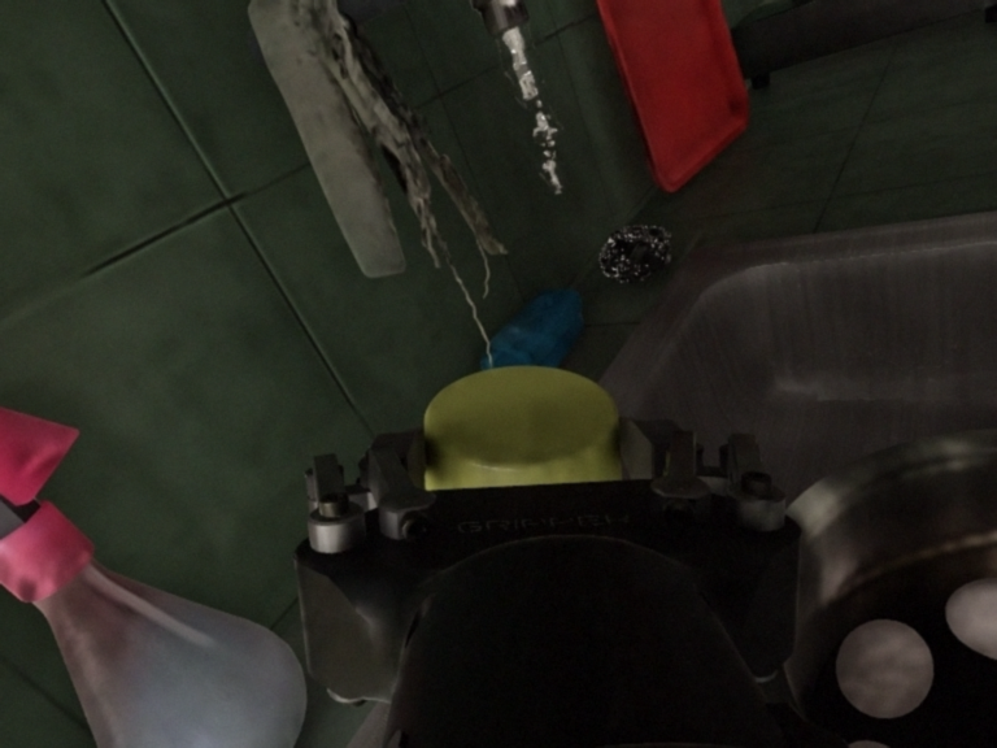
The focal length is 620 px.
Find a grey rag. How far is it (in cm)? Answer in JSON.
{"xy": [342, 149], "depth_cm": 32.8}
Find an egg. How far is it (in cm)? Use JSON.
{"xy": [888, 670], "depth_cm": 31.2}
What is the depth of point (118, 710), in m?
0.242
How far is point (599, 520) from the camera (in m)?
0.118
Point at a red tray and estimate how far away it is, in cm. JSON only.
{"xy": [684, 129], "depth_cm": 76.3}
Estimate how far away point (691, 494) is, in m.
0.113
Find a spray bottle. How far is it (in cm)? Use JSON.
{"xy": [197, 679], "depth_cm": 25.5}
